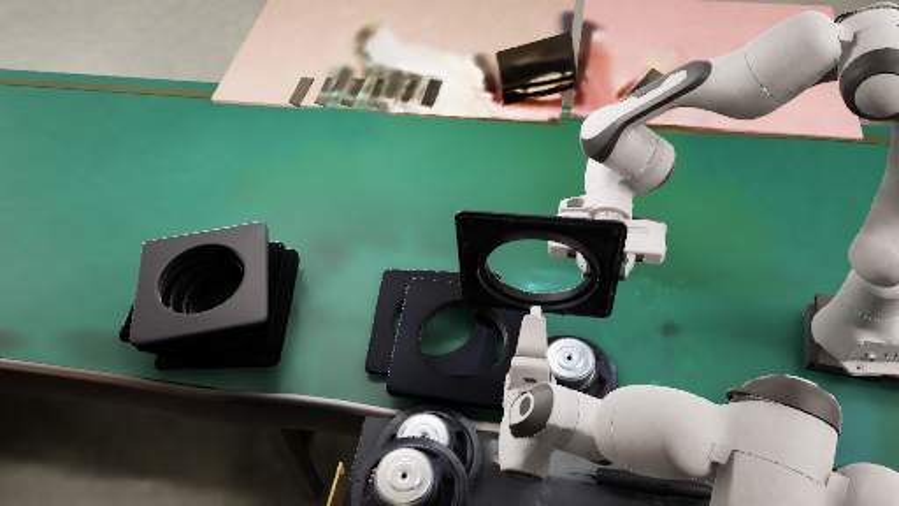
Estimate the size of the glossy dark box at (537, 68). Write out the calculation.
Real span ≈ 22.8 cm
Edge pixels: (497, 79), (573, 59)
Apparent span = sqrt((573 - 497)^2 + (79 - 59)^2) = 79 px
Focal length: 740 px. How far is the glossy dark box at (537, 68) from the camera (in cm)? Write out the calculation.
Depth = focal length * real span / apparent span = 740 * 22.8 / 79 = 213.6 cm
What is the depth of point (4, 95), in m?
2.278
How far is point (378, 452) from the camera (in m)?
1.340
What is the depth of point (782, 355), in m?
1.535
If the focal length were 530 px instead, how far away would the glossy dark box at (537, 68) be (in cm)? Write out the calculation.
Depth = focal length * real span / apparent span = 530 * 22.8 / 79 = 153.0 cm
